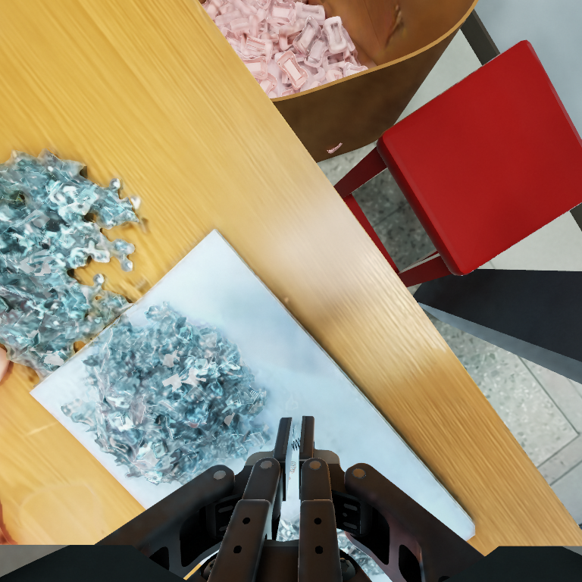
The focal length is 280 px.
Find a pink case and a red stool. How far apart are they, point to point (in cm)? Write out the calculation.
Pink case: pixel (252, 47), depth ≈ 76.7 cm
Red stool: pixel (460, 161), depth ≈ 46.5 cm
Difference across the image ≈ 61.9 cm
Depth difference = 76.7 - 46.5 = 30.2 cm
Distance = √(difference across the image² + depth difference²) = √(61.9² + 30.2²) = 68.9 cm
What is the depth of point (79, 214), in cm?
19.2
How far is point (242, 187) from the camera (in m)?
0.20
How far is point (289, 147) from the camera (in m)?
0.20
